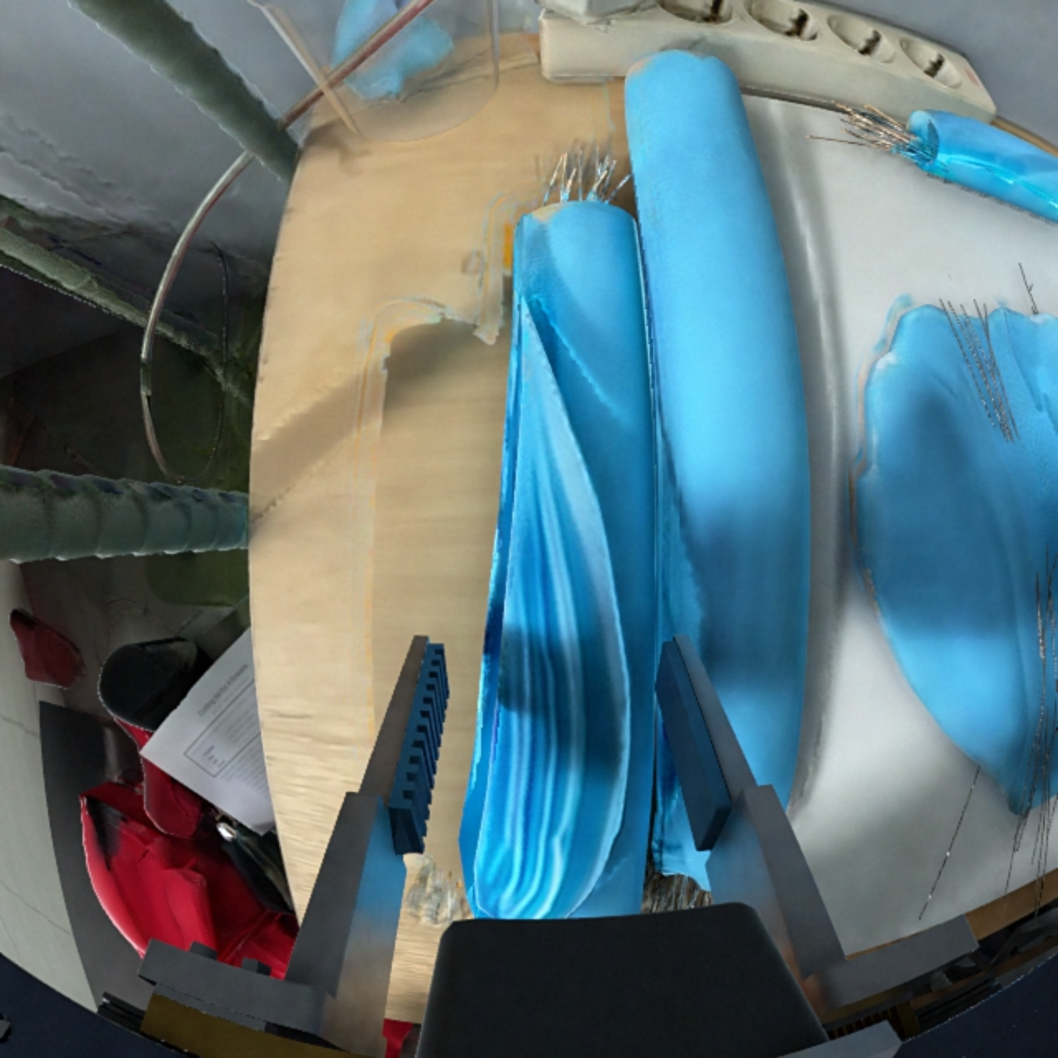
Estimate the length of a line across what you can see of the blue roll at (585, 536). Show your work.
Real span ≈ 4.4 cm
Edges: (496, 528), (657, 543)
Span in the image = √((657 - 496)² + (543 - 528)²) = 162 px
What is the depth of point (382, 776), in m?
0.08
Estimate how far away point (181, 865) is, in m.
0.34
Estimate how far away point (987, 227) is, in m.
0.16
